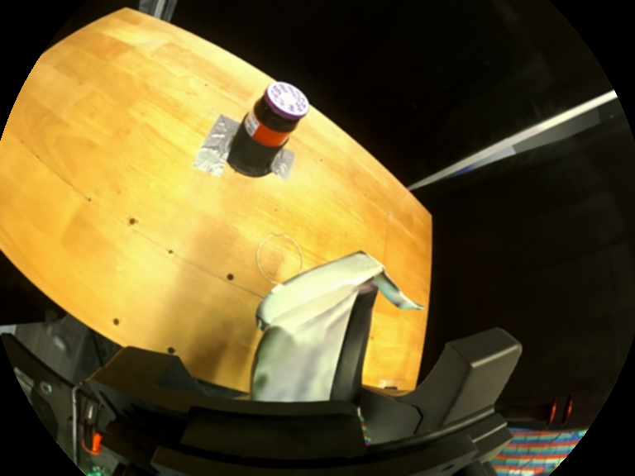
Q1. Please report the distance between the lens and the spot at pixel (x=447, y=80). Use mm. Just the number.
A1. 518

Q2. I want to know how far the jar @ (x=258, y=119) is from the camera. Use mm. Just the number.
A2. 270

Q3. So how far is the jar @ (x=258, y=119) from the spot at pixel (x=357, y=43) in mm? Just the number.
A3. 577

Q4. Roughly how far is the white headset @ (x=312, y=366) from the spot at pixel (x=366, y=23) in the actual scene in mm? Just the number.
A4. 715

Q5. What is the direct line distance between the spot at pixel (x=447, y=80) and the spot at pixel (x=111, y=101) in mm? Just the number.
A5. 856

